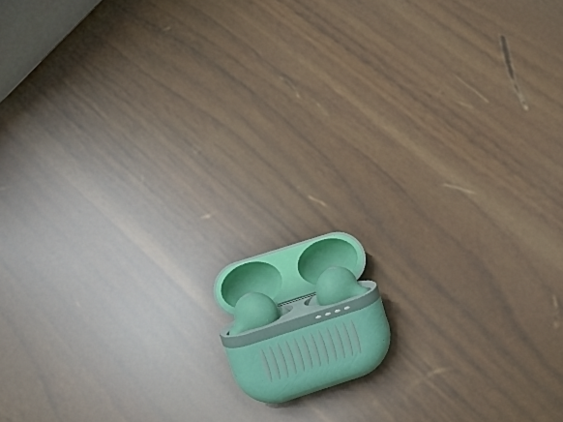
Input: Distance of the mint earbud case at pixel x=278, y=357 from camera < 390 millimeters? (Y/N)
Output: Y
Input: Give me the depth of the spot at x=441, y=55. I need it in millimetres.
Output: 287
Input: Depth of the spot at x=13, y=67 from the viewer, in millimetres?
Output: 293
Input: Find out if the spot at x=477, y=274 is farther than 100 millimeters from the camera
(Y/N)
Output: Y
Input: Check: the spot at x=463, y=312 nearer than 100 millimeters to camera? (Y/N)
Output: N
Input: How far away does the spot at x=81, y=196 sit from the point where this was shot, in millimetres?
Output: 286
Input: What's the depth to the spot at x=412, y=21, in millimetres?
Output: 294
